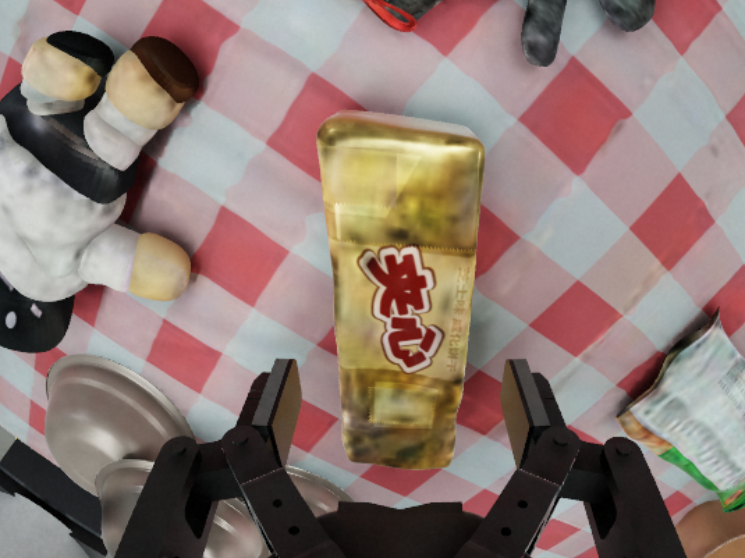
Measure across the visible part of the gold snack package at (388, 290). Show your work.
Physical size ≈ 5.4 cm
Endpoints: (334, 285), (471, 298)
Size in pixels = √((471 - 334)² + (298 - 285)²) = 138 px
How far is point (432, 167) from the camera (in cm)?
15.3
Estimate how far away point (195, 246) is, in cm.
21.5
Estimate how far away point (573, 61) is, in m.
0.173
